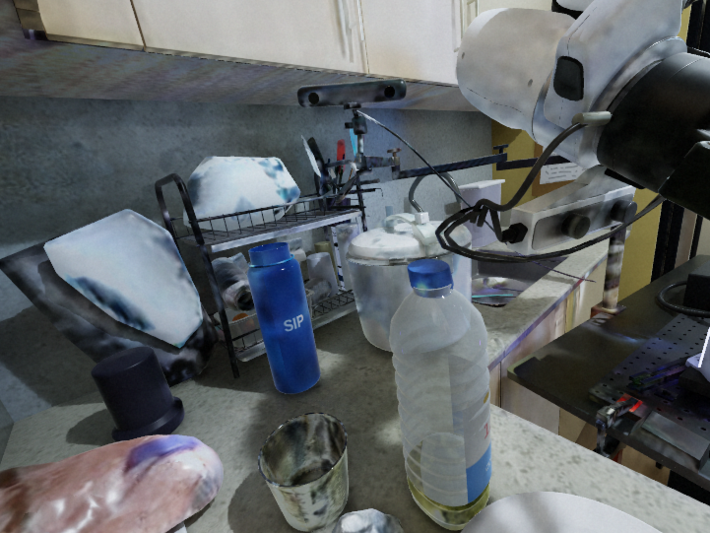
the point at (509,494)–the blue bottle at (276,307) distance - 41.0cm
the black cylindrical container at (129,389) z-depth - 49.8cm
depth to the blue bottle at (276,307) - 53.3cm
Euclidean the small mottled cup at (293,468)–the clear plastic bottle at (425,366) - 26.6cm
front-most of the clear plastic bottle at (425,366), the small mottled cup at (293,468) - The clear plastic bottle
